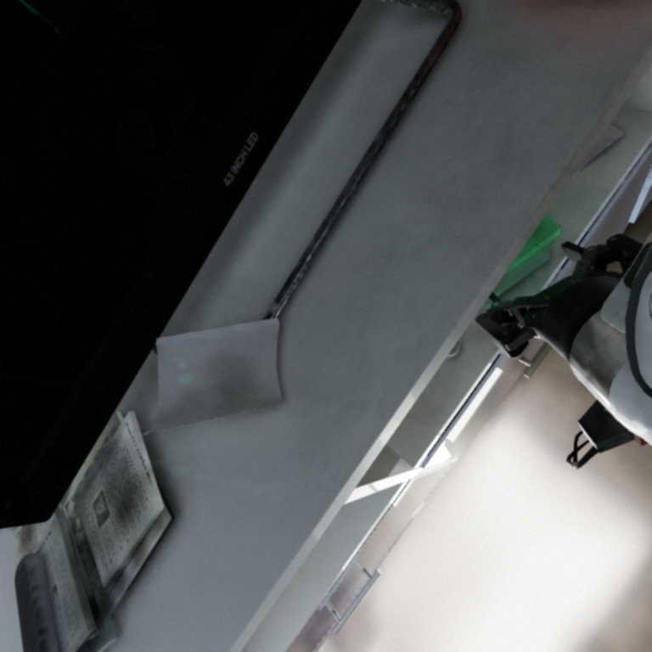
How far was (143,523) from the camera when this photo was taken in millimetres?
348

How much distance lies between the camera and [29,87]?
231 millimetres

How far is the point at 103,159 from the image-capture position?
0.275m

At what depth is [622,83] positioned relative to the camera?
240mm

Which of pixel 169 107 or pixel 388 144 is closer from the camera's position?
pixel 169 107

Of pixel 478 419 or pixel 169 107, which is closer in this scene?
pixel 169 107

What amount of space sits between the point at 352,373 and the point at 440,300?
94mm

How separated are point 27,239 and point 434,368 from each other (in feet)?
1.118

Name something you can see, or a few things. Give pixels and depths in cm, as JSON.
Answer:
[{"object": "printed pages", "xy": [119, 496], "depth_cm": 38.0}, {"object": "paper", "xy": [239, 383], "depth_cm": 34.5}]

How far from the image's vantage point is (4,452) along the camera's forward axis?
1.097ft

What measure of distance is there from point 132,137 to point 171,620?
1.457 ft

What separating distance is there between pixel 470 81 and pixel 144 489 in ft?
1.681

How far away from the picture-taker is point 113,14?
0.787 ft

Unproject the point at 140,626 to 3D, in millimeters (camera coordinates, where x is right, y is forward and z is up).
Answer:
(-190, 347, -308)

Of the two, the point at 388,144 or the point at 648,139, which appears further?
the point at 648,139

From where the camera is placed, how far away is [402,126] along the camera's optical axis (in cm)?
33.2

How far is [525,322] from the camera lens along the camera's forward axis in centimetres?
32.7

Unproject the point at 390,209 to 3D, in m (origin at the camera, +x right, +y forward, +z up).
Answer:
(0.060, 0.316, 0.109)
